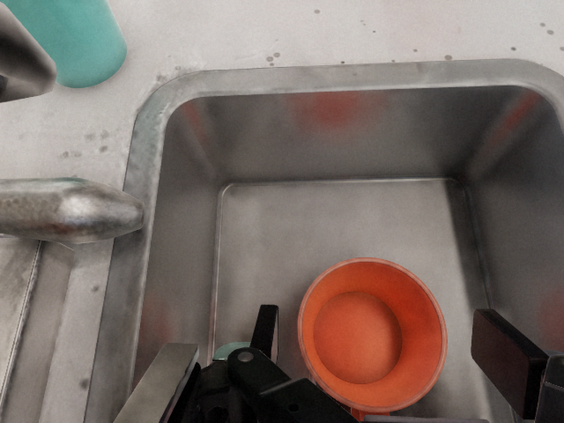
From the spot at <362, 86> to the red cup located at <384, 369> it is 13 centimetres.
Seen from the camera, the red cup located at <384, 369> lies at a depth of 17 centimetres.
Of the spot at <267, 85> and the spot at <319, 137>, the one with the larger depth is the spot at <319, 137>.
